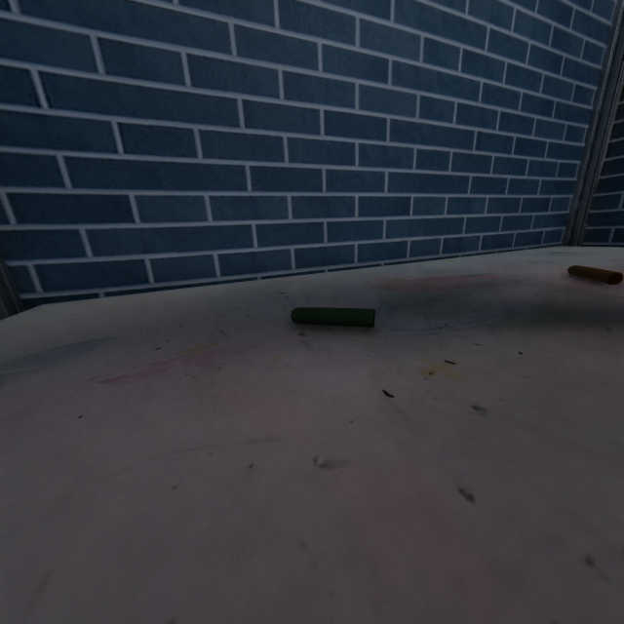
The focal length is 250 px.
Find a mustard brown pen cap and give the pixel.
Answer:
[590,271]

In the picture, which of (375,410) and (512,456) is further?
(375,410)

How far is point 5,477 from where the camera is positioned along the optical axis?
7.4 centimetres

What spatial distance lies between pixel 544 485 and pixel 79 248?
459 mm

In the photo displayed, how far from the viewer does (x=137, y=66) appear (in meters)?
0.302

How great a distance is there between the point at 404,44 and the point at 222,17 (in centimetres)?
28.6

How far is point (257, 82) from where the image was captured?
0.350 metres

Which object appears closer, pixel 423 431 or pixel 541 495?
pixel 541 495

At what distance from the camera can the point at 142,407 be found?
103mm

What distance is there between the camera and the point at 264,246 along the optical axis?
41.1cm

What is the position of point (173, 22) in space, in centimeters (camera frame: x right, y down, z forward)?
(-16.8, -35.0, 30.4)

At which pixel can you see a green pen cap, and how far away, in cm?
[318, 319], 17.5 cm

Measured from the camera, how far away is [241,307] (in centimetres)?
24.3

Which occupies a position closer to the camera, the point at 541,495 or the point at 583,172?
the point at 541,495

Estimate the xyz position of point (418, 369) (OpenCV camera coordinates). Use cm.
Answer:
(5.1, 2.7, 11.9)

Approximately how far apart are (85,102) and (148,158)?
0.249 feet

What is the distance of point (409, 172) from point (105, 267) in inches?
20.64

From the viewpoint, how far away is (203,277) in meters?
0.389

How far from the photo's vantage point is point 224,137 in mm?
353
